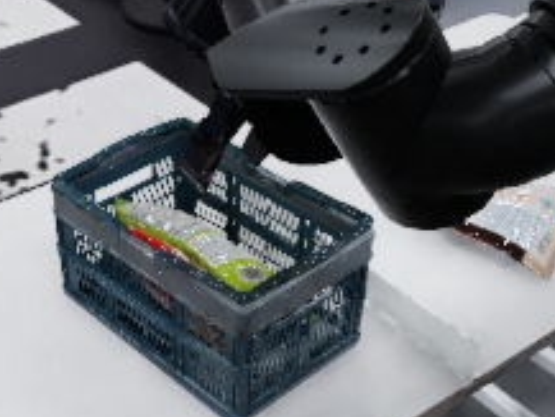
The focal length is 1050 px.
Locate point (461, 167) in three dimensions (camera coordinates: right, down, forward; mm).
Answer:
(94, -20, 552)

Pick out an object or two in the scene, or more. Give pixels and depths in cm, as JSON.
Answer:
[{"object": "white divider strip", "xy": [461, 354], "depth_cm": 115.2}, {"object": "dark blue-grey crate", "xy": [111, 290], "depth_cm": 113.9}]

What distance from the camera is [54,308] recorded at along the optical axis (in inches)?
47.66

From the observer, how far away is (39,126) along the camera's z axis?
296.6 cm

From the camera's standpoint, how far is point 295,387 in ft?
3.67

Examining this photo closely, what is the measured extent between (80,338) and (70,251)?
0.324 ft

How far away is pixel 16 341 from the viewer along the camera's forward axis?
116.1cm

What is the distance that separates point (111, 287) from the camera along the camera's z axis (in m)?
1.14

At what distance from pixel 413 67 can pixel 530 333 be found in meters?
0.75

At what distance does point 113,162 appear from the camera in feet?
3.91

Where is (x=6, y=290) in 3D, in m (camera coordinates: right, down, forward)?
(-0.323, 0.097, 1.232)

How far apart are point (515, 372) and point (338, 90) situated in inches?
71.96

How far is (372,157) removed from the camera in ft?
1.86

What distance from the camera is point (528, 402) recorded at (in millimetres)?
2180
